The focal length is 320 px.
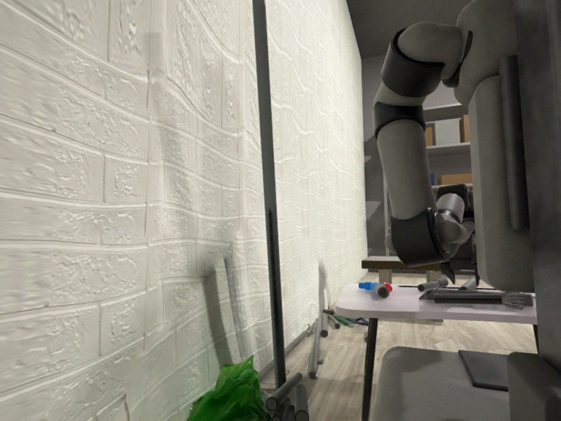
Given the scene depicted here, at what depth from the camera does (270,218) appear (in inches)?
32.42

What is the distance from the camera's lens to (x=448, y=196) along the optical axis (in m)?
0.677

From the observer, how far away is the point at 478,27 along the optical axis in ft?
1.455

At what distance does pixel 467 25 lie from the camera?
1.489ft

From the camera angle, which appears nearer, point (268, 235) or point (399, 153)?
point (399, 153)

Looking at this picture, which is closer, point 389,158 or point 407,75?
point 407,75

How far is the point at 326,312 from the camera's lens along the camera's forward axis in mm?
1762

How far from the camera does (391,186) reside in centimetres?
52.9

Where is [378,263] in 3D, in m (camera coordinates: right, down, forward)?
(0.525, 0.283, 1.721)

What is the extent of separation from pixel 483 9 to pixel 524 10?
0.341 ft

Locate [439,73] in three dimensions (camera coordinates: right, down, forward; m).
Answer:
(0.240, -0.207, 0.486)

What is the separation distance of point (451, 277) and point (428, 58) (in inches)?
22.48

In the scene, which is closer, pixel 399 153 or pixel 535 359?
pixel 535 359

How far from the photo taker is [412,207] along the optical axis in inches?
19.63

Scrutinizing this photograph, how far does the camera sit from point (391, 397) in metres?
0.440

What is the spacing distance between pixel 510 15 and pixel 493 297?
0.527 metres

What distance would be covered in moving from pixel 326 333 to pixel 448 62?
3.878 ft
